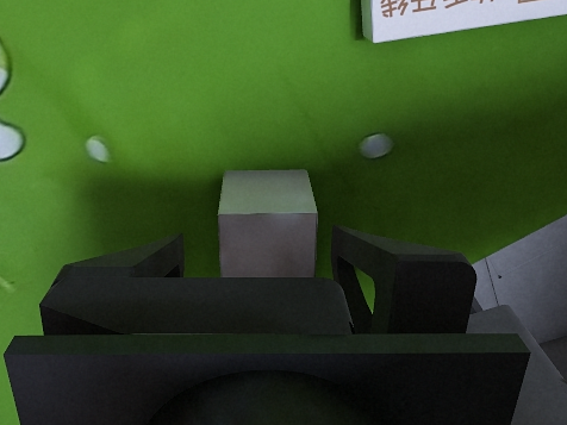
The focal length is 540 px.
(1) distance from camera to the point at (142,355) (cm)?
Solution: 10.3
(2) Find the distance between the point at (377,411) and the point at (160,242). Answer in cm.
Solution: 9.3
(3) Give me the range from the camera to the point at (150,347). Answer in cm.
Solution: 10.5
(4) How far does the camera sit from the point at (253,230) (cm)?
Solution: 19.2
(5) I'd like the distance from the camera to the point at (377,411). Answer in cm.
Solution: 11.3
